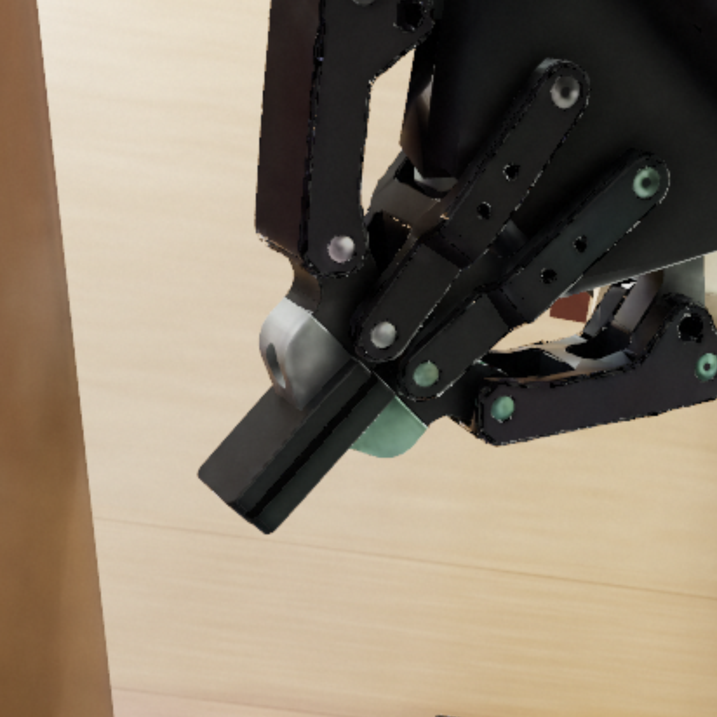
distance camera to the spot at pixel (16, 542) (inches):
13.2
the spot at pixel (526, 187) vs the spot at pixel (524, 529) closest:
spot at pixel (526, 187)
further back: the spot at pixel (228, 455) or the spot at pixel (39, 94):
spot at pixel (228, 455)
